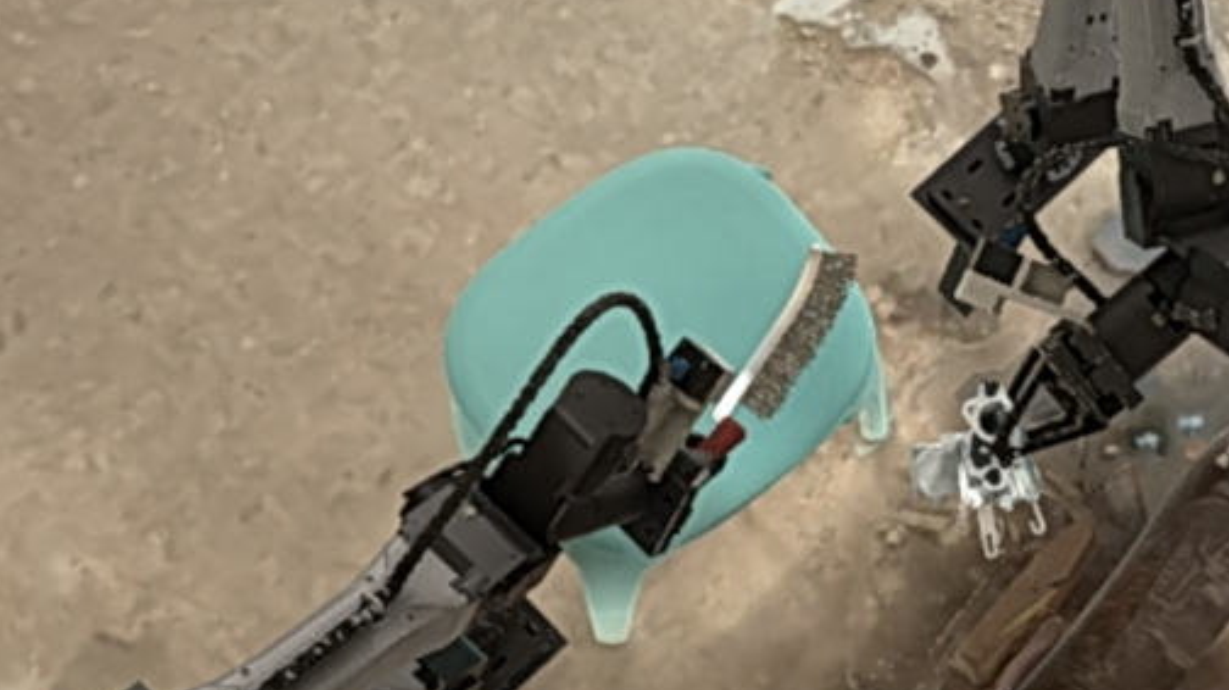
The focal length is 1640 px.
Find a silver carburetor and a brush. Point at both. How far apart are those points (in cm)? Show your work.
Silver carburetor: at (935, 474), depth ~ 111.7 cm
Brush: at (744, 388), depth ~ 122.0 cm
Gap across the image ~ 14.7 cm
Depth gap = 122.0 - 111.7 = 10.3 cm
Total distance = sqrt(gap across the image**2 + depth gap**2) = sqrt(14.7**2 + 10.3**2) = 17.9 cm
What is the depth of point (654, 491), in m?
1.121
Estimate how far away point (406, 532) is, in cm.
96.3
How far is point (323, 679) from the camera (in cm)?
89.1
